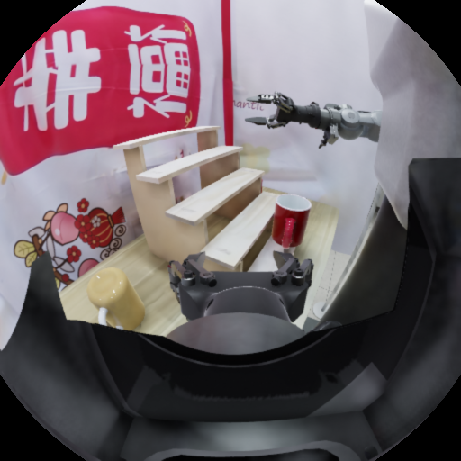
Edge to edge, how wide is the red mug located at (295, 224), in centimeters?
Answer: About 7.3 centimeters.
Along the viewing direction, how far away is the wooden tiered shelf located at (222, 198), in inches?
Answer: About 13.5 inches.
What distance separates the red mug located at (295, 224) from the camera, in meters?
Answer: It's about 0.369 meters away.
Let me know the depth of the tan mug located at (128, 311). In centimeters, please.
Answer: Somewhere near 26.5 centimeters.
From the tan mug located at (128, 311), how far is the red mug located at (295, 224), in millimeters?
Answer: Around 357 millimeters.
